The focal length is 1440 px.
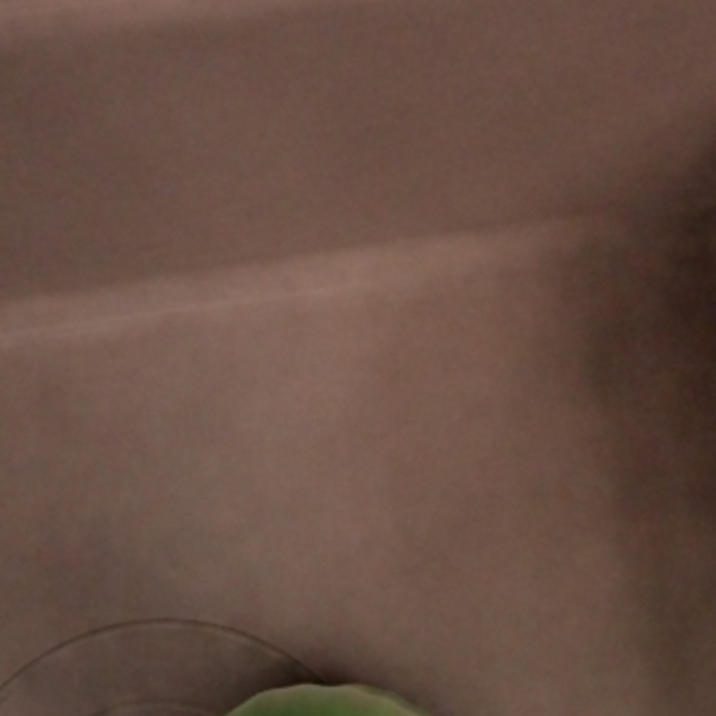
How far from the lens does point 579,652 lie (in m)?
0.173

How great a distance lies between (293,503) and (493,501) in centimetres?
2.5

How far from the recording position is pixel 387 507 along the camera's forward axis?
0.178m

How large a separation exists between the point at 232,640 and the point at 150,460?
2.5 cm

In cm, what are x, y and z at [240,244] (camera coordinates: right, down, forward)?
(-1.4, -1.4, 17.5)

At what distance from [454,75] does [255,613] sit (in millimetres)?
74

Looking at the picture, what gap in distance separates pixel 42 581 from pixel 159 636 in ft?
0.054

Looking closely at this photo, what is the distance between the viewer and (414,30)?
4.98 inches

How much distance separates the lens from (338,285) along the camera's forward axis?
7.24 inches

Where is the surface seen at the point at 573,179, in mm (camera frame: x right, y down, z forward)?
(25, -21, 167)

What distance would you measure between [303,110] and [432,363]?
0.165 feet

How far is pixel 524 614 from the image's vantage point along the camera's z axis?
17.4 centimetres

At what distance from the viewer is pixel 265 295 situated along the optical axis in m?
0.184

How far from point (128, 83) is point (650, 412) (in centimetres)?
8.0

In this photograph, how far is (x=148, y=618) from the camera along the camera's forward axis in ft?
0.583

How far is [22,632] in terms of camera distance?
0.587 ft

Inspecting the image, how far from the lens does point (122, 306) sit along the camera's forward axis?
185mm

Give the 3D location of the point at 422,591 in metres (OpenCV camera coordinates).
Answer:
(0.008, 0.028, 0.176)
